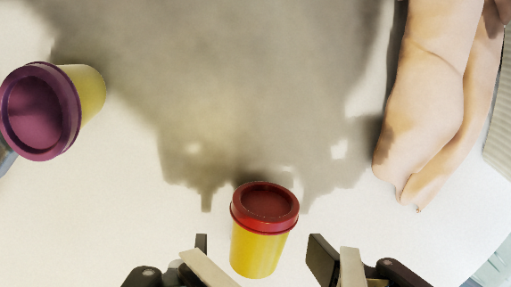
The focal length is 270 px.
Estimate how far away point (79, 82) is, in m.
0.117
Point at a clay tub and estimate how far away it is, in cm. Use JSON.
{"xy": [270, 213], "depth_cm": 15.9}
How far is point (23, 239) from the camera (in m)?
0.211
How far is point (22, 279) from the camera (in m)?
0.240
